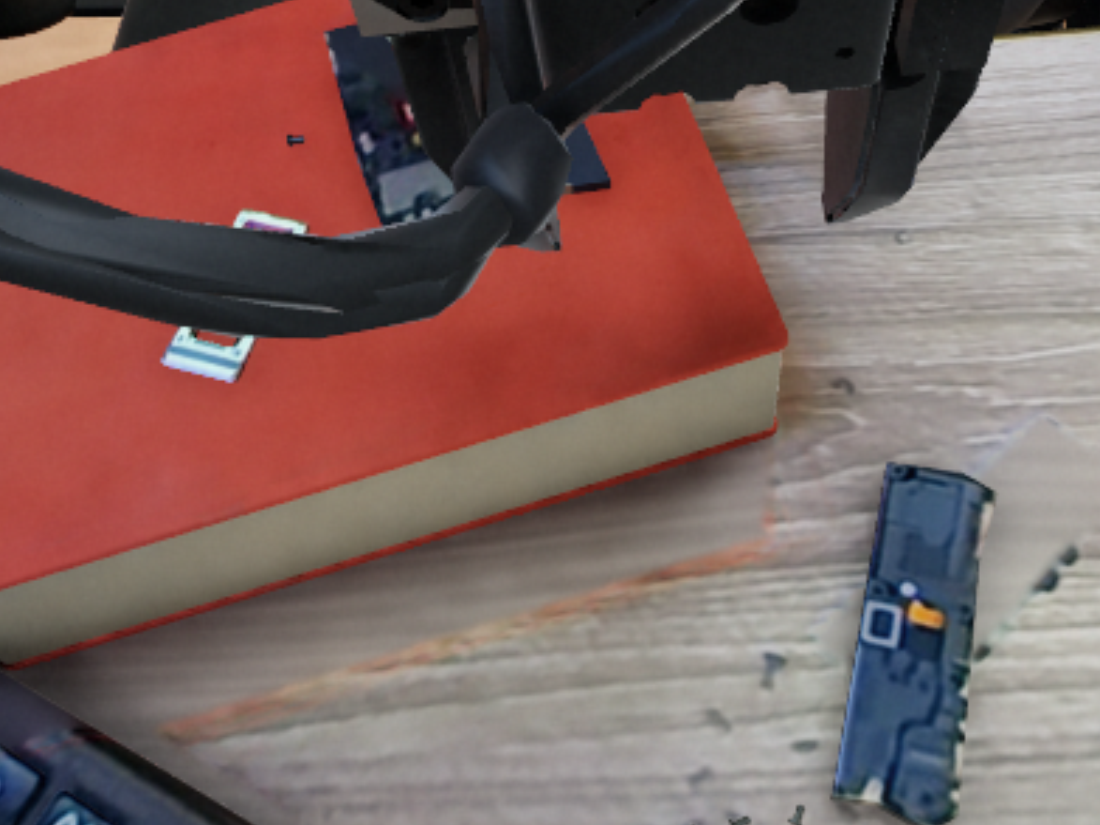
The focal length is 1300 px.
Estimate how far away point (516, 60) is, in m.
0.108
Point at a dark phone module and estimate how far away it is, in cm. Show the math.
Position in the image: (926, 556)
Edges: (893, 815), (946, 470)
Size in pixels = √((946 − 893)² + (815 − 470)²) = 349 px
Real size ≈ 6.5 cm
Distance = focal length × real size ÷ size in pixels = 1300 × 6.5 ÷ 349 = 24.2 cm
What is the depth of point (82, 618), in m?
0.246
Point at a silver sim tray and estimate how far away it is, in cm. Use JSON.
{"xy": [218, 361], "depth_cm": 23.9}
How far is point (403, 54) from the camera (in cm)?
16.5
